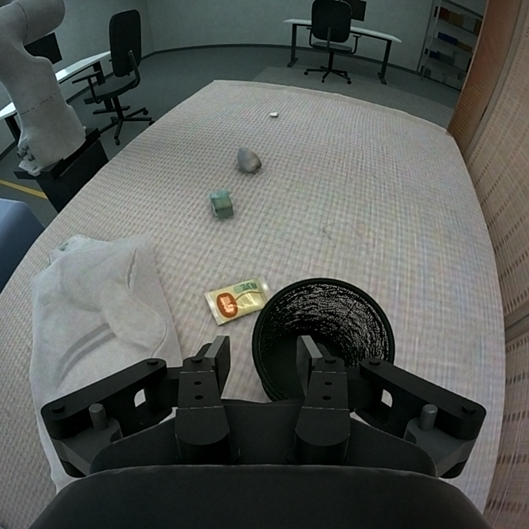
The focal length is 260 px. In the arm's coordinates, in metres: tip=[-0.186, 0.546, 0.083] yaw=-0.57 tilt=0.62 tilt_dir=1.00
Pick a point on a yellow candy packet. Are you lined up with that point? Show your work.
Yellow candy packet: pixel (225, 299)
Spot straight below the gripper: (263, 379)
Offset right in the picture: about -0.038 m
Offset up in the picture: about 0.080 m
Picture right, in the arm's axes = (cos(yaw), sin(yaw)) = (cos(-0.57), sin(-0.57)) = (0.842, -0.540)
Picture up, in the arm's axes = (-sin(yaw), cos(yaw)) = (0.540, 0.842)
Move = offset right * picture right + offset up * picture up = -0.038 * (0.842, -0.540) + 0.080 * (0.540, 0.842) = (0.011, 0.088) m
New position = tip + move = (-0.186, 0.546) + (0.011, 0.088) = (-0.175, 0.634) m
Length of the move = sqrt(0.011^2 + 0.088^2) = 0.089 m
Lined up (within 0.02 m)? 0.089 >= 0.02, so no
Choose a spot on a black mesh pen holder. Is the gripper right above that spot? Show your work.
Black mesh pen holder: pixel (282, 368)
Spot straight below the gripper: (263, 379)
Offset right in the picture: about 0.017 m
Offset up in the picture: about 0.011 m
Picture right, in the arm's axes = (cos(yaw), sin(yaw)) = (cos(-0.57), sin(-0.57)) = (0.842, -0.540)
Picture up, in the arm's axes = (-sin(yaw), cos(yaw)) = (0.540, 0.842)
Move = offset right * picture right + offset up * picture up = 0.017 * (0.842, -0.540) + 0.011 * (0.540, 0.842) = (0.020, 0.000) m
New position = tip + move = (-0.186, 0.546) + (0.020, 0.000) = (-0.166, 0.546) m
Length of the move = sqrt(0.020^2 + 0.000^2) = 0.02000 m
Lined up (within 0.02 m)? 0.02000 >= 0.02, so no
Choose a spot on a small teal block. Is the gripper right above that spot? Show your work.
Small teal block: pixel (222, 208)
Spot straight below the gripper: (263, 379)
Offset right in the picture: about -0.052 m
Offset up in the picture: about 0.200 m
Picture right, in the arm's axes = (cos(yaw), sin(yaw)) = (cos(-0.57), sin(-0.57)) = (0.842, -0.540)
Picture up, in the arm's axes = (-sin(yaw), cos(yaw)) = (0.540, 0.842)
Move = offset right * picture right + offset up * picture up = -0.052 * (0.842, -0.540) + 0.200 * (0.540, 0.842) = (0.064, 0.196) m
New position = tip + move = (-0.186, 0.546) + (0.064, 0.196) = (-0.122, 0.742) m
Length of the move = sqrt(0.064^2 + 0.196^2) = 0.206 m
Lined up (within 0.02 m)? 0.206 >= 0.02, so no
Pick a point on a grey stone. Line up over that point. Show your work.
Grey stone: pixel (246, 160)
Spot straight below the gripper: (263, 379)
Offset right in the picture: about -0.025 m
Offset up in the picture: about 0.296 m
Picture right, in the arm's axes = (cos(yaw), sin(yaw)) = (cos(-0.57), sin(-0.57)) = (0.842, -0.540)
Picture up, in the arm's axes = (-sin(yaw), cos(yaw)) = (0.540, 0.842)
Move = offset right * picture right + offset up * picture up = -0.025 * (0.842, -0.540) + 0.296 * (0.540, 0.842) = (0.139, 0.263) m
New position = tip + move = (-0.186, 0.546) + (0.139, 0.263) = (-0.047, 0.809) m
Length of the move = sqrt(0.139^2 + 0.263^2) = 0.297 m
Already lined up (within 0.02 m)? 0.297 >= 0.02, so no
